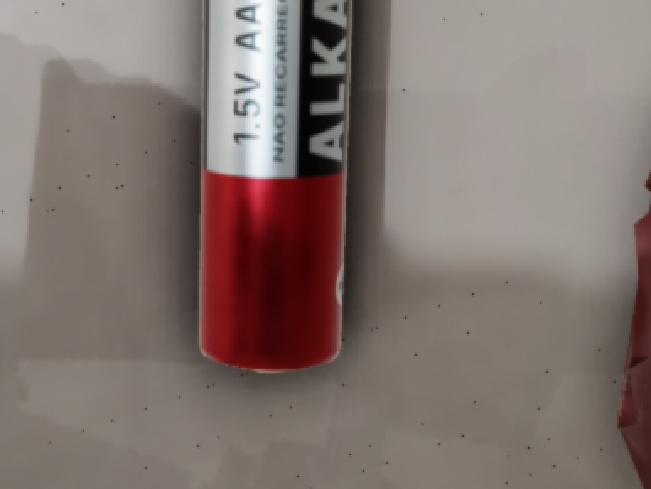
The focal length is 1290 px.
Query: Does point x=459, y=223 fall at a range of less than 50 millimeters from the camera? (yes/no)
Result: No.
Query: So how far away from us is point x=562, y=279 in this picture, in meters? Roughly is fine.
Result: 0.10 meters from the camera.
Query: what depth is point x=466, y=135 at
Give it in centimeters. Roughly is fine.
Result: It's roughly 10 centimeters from the lens.
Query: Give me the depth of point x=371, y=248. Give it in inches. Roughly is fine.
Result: Depth: 4 inches.
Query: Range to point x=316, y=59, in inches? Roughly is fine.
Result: The depth is 3 inches.
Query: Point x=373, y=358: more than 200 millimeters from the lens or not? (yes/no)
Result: No.
